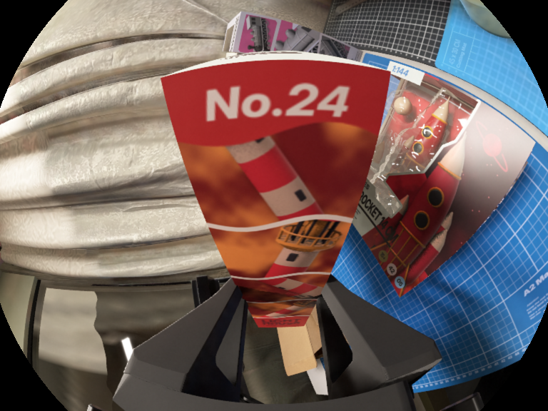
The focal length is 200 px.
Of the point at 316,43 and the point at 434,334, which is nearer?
the point at 434,334

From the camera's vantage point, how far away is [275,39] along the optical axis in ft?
0.683

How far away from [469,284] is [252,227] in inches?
9.80

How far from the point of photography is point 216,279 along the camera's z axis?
0.858 metres

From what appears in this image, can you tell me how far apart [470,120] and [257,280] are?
17.5 cm

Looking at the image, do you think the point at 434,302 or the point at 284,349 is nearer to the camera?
the point at 434,302

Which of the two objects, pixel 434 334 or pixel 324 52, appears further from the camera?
pixel 324 52

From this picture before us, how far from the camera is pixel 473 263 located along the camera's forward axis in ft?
0.433

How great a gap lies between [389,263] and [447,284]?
0.317 feet

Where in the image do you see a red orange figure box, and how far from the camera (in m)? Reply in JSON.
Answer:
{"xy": [305, 127], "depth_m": 0.033}

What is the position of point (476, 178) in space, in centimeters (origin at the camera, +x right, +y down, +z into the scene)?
(14.3, -1.9, 8.9)

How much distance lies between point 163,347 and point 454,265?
10.39 inches

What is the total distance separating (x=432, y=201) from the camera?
5.01 inches

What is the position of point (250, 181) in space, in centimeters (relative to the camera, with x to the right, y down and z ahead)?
(-0.5, -0.5, 4.2)

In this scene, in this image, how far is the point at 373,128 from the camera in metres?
0.033

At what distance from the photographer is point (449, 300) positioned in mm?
154

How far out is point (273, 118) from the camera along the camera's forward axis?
32mm

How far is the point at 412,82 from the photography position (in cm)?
12.4
